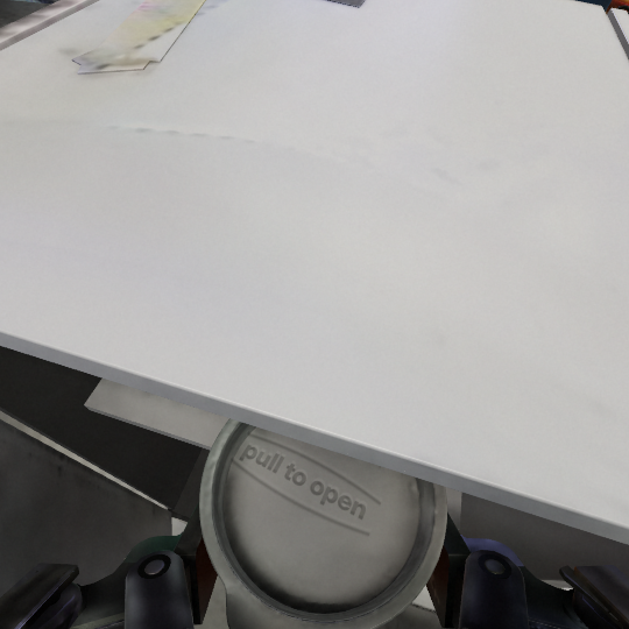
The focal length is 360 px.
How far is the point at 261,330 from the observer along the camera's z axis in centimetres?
7.5

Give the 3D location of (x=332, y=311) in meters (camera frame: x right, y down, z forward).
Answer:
(0.004, 0.000, 0.079)

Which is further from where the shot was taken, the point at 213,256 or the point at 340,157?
the point at 340,157

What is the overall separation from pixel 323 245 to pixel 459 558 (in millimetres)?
84

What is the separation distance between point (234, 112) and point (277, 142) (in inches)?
0.85

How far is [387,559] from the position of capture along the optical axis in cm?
9.5

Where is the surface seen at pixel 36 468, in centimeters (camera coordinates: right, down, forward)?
(-15.0, 8.4, 19.1)

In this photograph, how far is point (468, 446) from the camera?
2.54 inches

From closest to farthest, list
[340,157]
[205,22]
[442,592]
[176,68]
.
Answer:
[442,592] → [340,157] → [176,68] → [205,22]

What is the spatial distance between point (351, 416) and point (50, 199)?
0.296ft

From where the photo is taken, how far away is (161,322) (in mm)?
74

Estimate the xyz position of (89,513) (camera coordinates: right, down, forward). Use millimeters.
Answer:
(-154, 136, 239)

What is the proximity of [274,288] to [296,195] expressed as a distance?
3.4 cm

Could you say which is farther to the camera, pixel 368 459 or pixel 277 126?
pixel 277 126

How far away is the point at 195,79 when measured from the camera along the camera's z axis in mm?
135

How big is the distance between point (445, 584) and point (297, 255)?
8.9 centimetres

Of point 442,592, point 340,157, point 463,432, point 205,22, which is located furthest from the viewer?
point 205,22

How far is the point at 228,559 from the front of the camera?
86 millimetres

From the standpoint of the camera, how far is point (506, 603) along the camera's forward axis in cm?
6.9

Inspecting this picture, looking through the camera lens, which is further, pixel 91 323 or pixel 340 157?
pixel 340 157

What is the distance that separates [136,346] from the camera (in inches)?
2.76

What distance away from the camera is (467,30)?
188 mm

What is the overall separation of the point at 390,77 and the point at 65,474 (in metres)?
0.275
